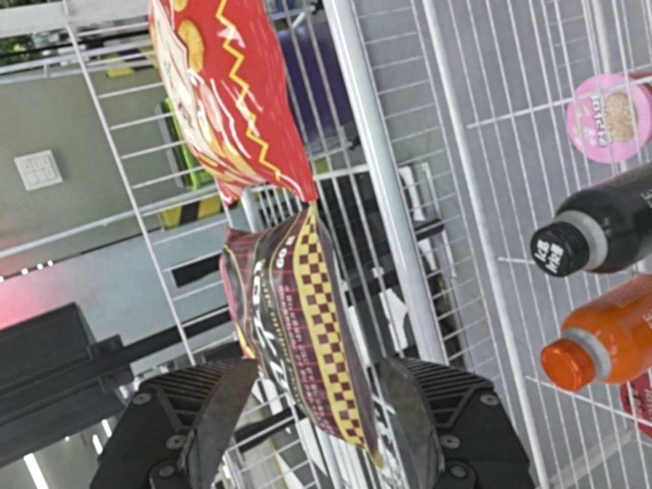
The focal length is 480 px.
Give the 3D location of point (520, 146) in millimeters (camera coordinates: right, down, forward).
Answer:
(497, -249, 1226)

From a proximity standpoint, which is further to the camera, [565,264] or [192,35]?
[565,264]

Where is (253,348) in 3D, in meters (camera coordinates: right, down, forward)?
(-0.050, 0.072, 0.335)

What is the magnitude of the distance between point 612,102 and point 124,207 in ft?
5.60

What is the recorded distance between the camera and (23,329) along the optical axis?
1.27 metres

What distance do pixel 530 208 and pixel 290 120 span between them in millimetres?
1183

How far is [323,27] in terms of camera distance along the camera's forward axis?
1600 mm

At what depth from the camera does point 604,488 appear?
1.37 m

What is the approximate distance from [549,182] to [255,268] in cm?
107.0

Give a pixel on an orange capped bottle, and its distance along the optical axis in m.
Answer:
(602, 350), 0.355 m

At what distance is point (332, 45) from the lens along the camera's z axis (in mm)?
1618

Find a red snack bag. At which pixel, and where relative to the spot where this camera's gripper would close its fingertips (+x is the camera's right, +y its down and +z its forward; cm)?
(241, 52), offset (-3.7, -13.8, 2.0)

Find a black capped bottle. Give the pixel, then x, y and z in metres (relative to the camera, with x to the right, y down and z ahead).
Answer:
[612, 233], at (0.191, -0.007, 0.322)

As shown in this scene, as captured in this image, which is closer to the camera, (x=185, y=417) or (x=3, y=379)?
(x=185, y=417)

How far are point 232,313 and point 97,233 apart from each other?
1.64 meters

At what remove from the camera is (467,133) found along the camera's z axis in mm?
1376

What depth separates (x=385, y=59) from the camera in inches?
62.76

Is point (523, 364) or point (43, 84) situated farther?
point (43, 84)

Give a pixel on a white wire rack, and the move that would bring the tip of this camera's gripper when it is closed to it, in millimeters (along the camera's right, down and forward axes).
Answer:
(608, 447), offset (404, 241, 474)

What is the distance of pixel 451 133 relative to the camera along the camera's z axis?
1436 mm

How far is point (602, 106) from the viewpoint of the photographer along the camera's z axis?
15.76 inches
